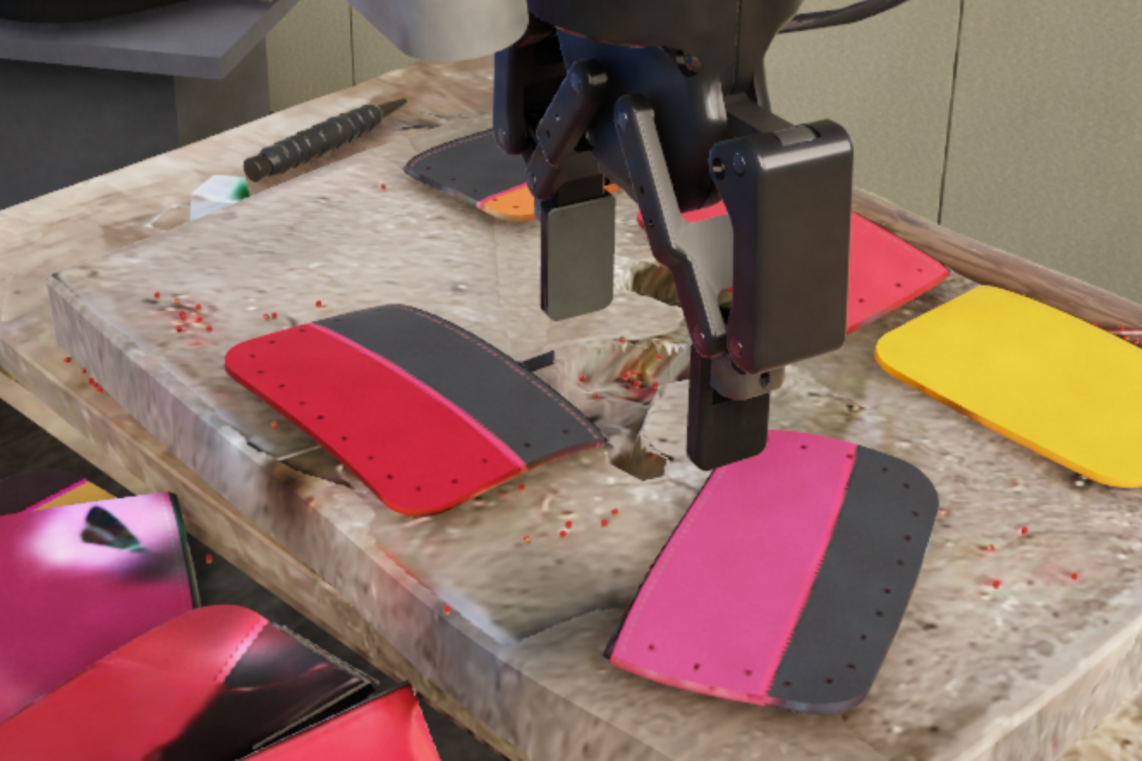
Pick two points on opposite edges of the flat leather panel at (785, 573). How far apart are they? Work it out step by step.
Actual span ≈ 7.0 cm
Opposite edges: (675, 529), (901, 620)
Span in the image = √((901 − 675)² + (620 − 529)²) = 244 px
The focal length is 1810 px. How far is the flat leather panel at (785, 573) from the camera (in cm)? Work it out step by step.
Depth = focal length × actual span ÷ span in the image = 1810 × 7.0 ÷ 244 = 51.9 cm
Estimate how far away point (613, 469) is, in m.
0.561
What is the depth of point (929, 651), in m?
0.493
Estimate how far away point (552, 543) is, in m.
0.527
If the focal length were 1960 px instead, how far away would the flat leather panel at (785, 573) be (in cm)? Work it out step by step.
Depth = focal length × actual span ÷ span in the image = 1960 × 7.0 ÷ 244 = 56.2 cm
